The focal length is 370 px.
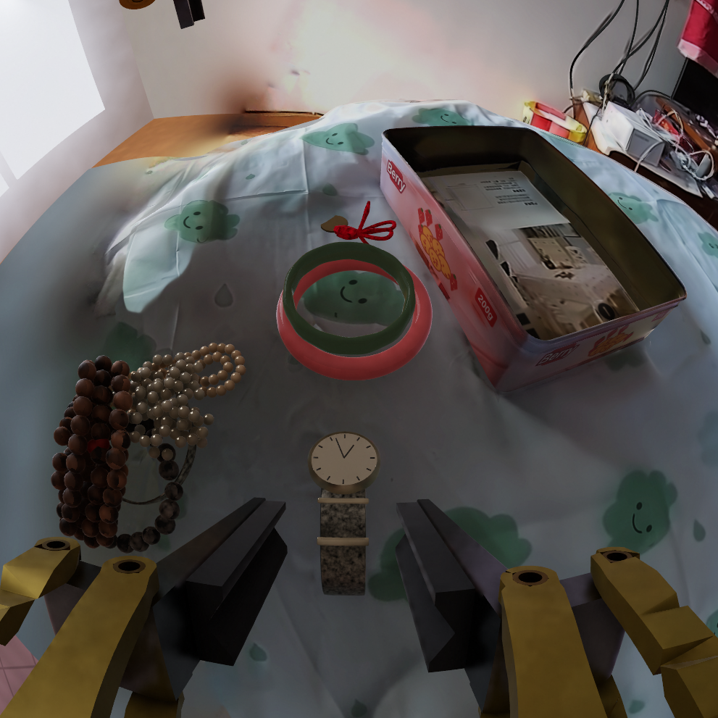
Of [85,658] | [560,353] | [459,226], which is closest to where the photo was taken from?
[85,658]

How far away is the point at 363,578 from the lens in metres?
0.116

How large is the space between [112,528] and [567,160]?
380mm

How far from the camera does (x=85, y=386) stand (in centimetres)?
13.0

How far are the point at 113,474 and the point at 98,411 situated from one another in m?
0.028

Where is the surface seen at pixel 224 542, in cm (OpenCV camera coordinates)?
(-3.3, 4.4, 7.9)

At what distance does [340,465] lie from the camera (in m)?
0.130

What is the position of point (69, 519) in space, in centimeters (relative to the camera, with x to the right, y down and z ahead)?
(-12.7, 7.0, 11.7)

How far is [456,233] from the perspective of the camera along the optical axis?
0.605 feet

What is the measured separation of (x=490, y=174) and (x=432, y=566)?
0.320m

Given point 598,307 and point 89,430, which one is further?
point 598,307

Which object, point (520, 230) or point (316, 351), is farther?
point (520, 230)

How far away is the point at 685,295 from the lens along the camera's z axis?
6.54 inches

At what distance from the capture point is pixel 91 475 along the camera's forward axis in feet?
0.409

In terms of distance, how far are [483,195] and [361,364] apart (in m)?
0.193

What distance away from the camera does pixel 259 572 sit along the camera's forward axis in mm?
89

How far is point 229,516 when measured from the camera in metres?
0.097
